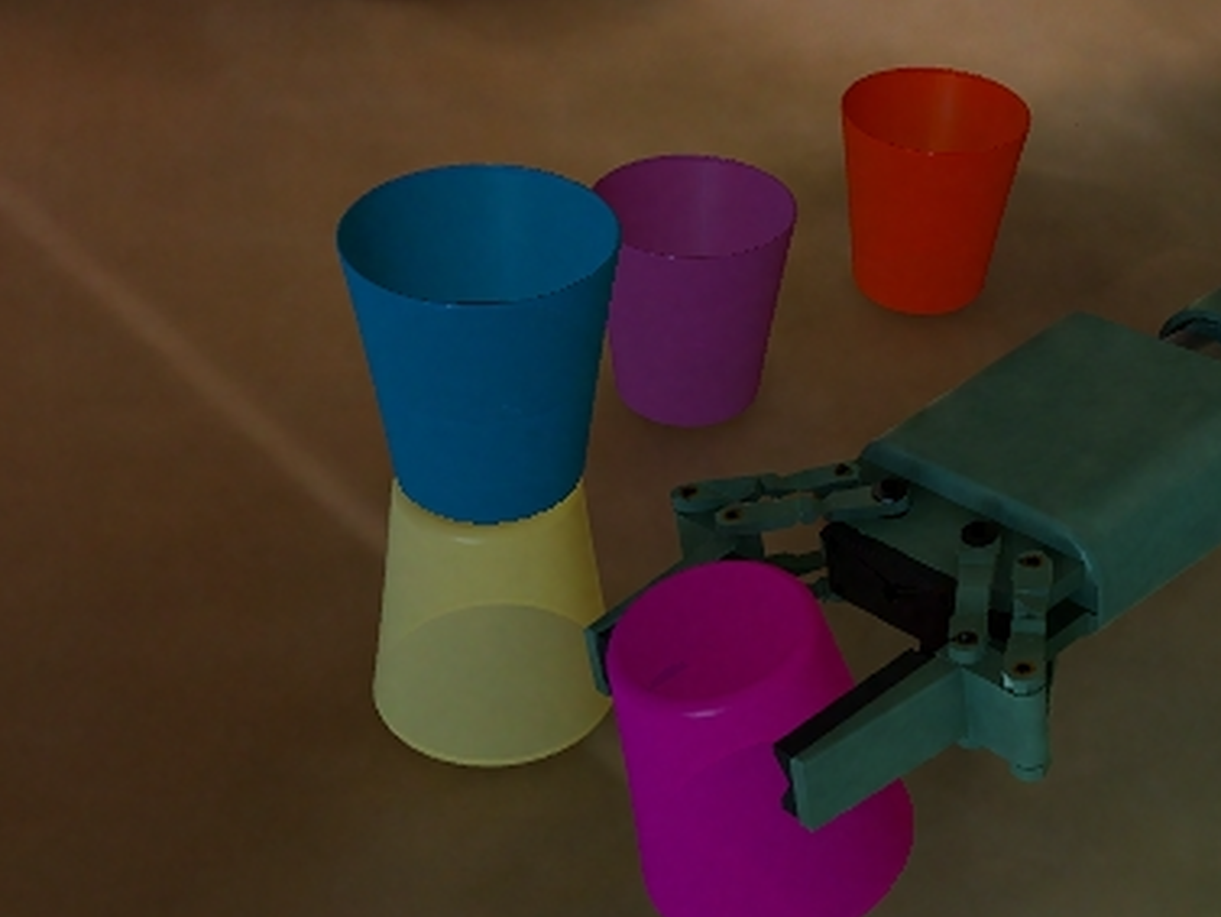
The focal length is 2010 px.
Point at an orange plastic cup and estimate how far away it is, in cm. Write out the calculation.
Position in the image: (950, 137)
Endpoints: (935, 68), (935, 314)
Apparent size = 314 - 68 = 246 px
True size ≈ 10.5 cm
Depth = focal length × true size / apparent size = 2010 × 10.5 / 246 = 85.8 cm
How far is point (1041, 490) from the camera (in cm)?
56.0
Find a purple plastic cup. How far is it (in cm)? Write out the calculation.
Position in the image: (688, 283)
Endpoints: (688, 155), (719, 420)
Apparent size = √((719 - 688)² + (420 - 155)²) = 267 px
True size ≈ 10.4 cm
Depth = focal length × true size / apparent size = 2010 × 10.4 / 267 = 78.3 cm
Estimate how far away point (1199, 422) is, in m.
0.579
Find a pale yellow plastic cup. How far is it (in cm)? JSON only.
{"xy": [474, 594], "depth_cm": 59.0}
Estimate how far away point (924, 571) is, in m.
0.548
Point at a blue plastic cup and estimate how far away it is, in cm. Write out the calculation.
Position in the image: (471, 413)
Endpoints: (479, 166), (479, 524)
Apparent size = 524 - 166 = 358 px
True size ≈ 10.5 cm
Depth = focal length × true size / apparent size = 2010 × 10.5 / 358 = 59.0 cm
